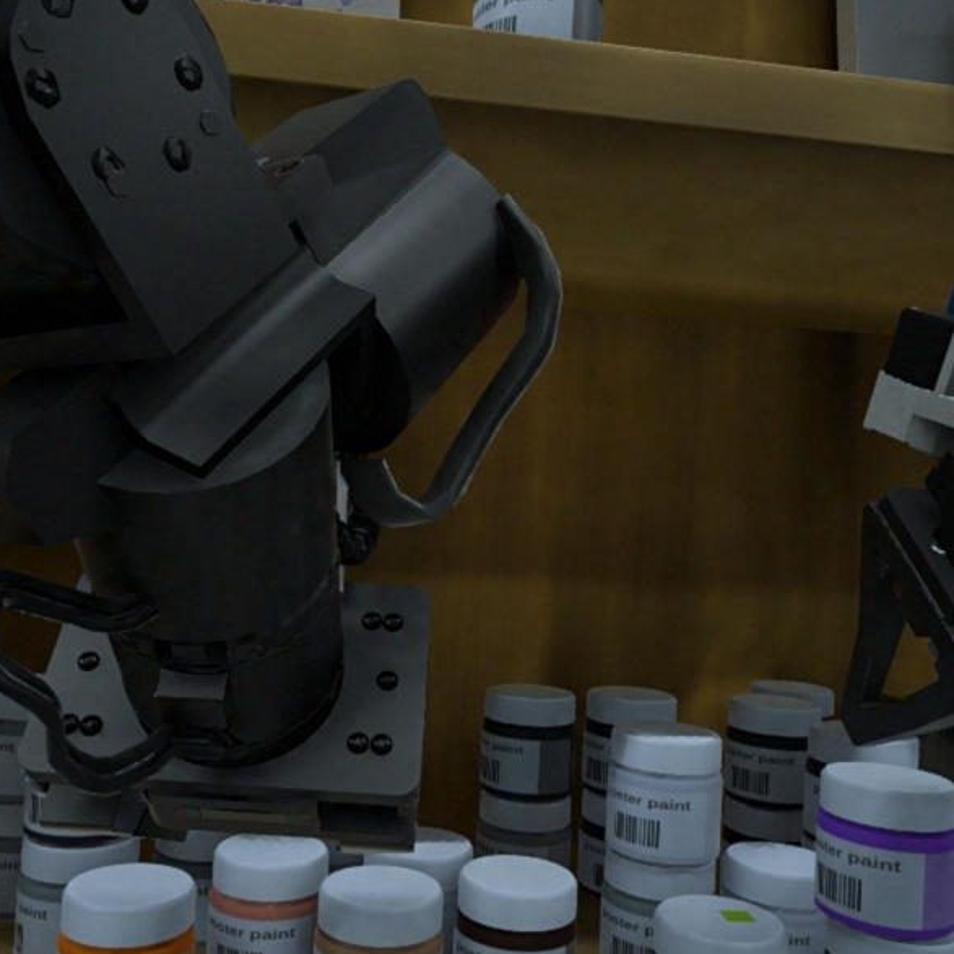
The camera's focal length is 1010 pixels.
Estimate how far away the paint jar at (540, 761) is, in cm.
51.6
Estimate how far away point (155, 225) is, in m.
0.16
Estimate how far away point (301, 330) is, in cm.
20.4
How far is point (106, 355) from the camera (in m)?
0.17
